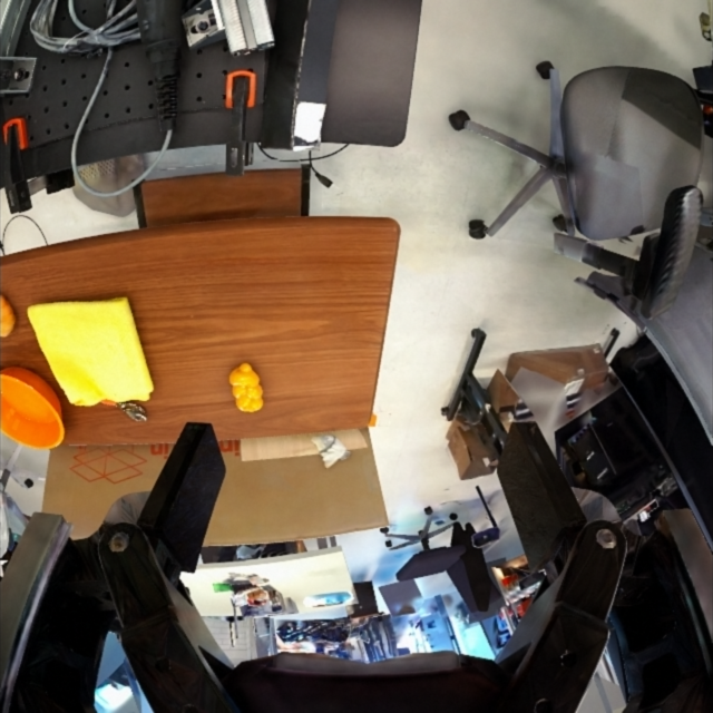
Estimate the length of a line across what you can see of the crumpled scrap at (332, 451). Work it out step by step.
Physical size ≈ 4.7 cm
Endpoints: (324, 435), (337, 460)
Size in the image = √((337 − 324)² + (460 − 435)²) = 28 px
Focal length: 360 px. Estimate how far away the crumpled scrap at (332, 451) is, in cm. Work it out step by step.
Distance from the camera = focal length × physical size / size in the image = 360 × 4.7 / 28 = 60.4 cm
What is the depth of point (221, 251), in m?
0.359
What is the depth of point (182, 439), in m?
0.088
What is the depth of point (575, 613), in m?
0.042
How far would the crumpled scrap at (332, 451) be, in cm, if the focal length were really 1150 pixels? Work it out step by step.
Distance from the camera = focal length × physical size / size in the image = 1150 × 4.7 / 28 = 193.0 cm
